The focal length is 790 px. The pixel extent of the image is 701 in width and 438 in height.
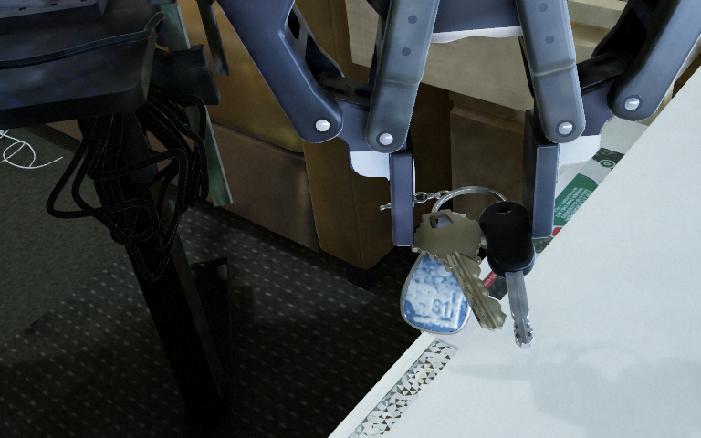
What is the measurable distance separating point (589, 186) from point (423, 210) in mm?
810

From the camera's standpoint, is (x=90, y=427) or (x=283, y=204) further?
(x=283, y=204)

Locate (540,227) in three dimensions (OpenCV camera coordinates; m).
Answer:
(0.061, 0.003, 0.253)

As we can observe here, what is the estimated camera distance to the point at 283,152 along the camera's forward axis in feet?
4.325

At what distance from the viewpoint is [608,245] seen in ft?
1.081

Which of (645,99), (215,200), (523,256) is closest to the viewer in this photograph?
(645,99)

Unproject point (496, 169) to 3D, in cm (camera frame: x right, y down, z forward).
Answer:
(22.6, -7.7, 122.6)

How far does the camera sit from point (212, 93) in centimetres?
70.7

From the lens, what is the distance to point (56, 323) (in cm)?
143.8

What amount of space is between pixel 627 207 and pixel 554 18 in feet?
0.548

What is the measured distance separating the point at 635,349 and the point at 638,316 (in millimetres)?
17

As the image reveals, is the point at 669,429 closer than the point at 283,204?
Yes

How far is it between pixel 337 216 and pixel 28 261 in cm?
71.3

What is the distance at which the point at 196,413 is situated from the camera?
1129mm

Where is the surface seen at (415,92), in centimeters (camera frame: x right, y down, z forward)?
(1.8, -3.5, 22.1)

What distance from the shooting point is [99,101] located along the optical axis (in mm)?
549

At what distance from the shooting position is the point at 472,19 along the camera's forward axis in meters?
0.211

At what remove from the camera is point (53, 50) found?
0.610 m

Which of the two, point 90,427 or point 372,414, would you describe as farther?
point 90,427

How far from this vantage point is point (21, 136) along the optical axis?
79.40 inches

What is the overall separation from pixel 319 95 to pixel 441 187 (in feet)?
4.084

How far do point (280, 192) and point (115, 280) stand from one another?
388mm

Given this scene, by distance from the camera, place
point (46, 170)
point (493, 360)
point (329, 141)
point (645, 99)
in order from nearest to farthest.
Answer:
point (645, 99) < point (493, 360) < point (329, 141) < point (46, 170)
